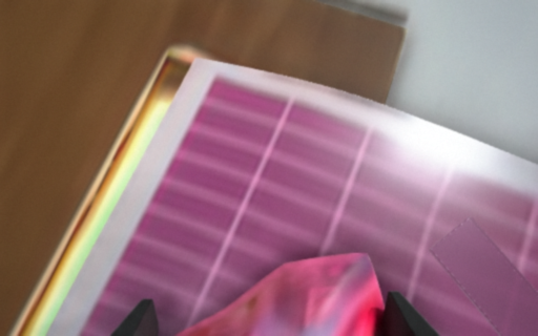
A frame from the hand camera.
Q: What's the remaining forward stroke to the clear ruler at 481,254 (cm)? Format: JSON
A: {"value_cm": 1.8}
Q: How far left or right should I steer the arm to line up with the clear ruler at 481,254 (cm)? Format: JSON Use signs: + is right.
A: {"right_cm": 7.0}
